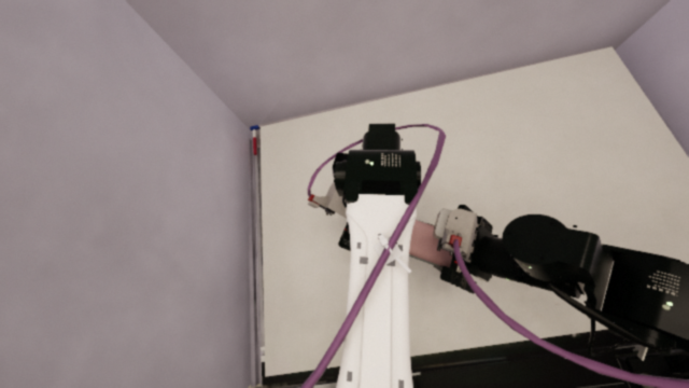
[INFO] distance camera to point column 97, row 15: 14.0 inches
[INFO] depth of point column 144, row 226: 14.7 inches
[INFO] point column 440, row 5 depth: 19.8 inches
